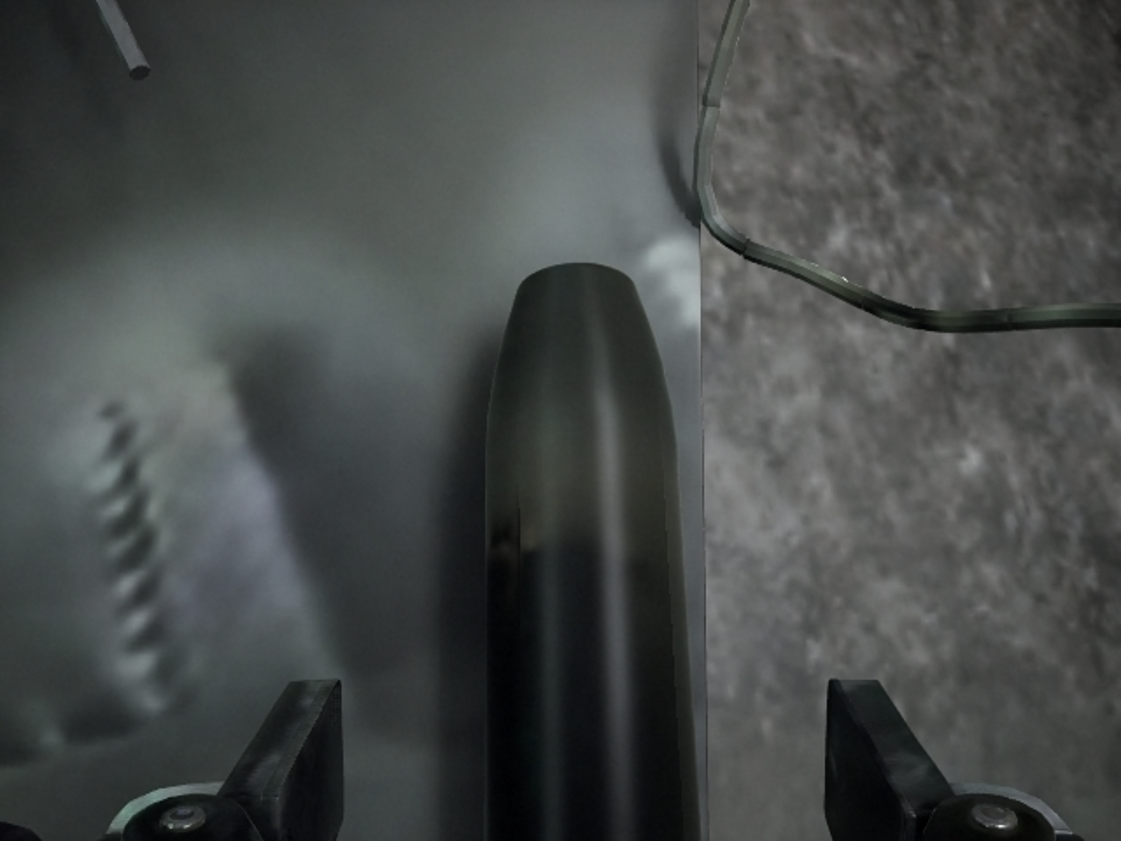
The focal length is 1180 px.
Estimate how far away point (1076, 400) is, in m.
1.386
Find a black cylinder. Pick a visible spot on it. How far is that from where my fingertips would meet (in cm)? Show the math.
Where the fingertips would meet: pixel (579, 728), depth ≈ 17.2 cm
Black cylinder: pixel (557, 491), depth ≈ 21.6 cm
Ahead = object depth − fingertip depth = 21.6 − 17.2 = 4.4 cm
Right of the fingertips ≈ -0.3 cm
Down from the fingertips ≈ -3.2 cm
Total distance = √(ahead² + right² + down²) = √(4.4² + (-0.3)² + (-3.2)²) = 5.4 cm
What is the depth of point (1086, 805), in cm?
122.4
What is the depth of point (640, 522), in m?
0.217
